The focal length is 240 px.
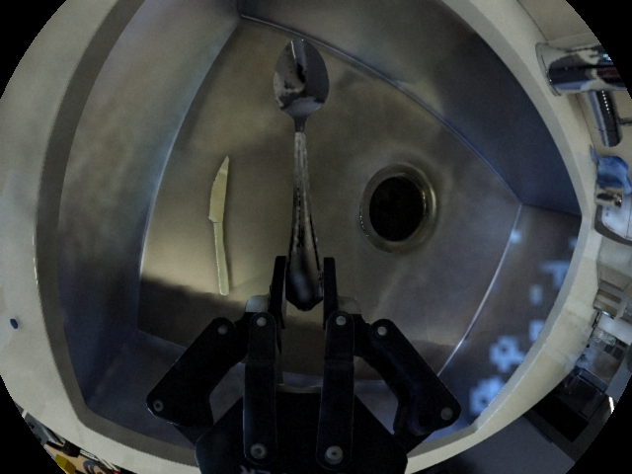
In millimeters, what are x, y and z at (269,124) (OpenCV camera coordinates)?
(-48, -114, 219)

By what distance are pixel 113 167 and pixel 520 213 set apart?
57.5cm

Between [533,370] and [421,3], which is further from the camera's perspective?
[533,370]

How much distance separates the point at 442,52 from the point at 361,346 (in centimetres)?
23.6

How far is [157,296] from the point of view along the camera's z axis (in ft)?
0.75

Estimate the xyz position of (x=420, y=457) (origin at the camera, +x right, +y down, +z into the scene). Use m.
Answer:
(0.142, 0.301, 0.201)

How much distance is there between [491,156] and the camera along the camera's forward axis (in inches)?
10.61

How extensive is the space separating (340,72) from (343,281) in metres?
0.25

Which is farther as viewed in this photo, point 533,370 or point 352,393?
point 533,370

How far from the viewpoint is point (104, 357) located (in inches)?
5.83

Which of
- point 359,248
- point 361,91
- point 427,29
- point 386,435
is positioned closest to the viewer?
point 386,435

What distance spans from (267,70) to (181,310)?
0.937 ft

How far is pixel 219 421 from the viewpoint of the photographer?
0.224 ft

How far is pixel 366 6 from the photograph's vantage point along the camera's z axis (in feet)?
0.41

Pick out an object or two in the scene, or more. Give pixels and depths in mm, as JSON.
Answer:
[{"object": "beige knife", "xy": [218, 202], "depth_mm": 221}, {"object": "silver spoon", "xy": [303, 274], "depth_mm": 127}]

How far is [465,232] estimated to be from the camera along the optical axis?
319mm

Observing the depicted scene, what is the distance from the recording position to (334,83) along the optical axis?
0.725 ft

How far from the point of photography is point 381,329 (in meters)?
0.10
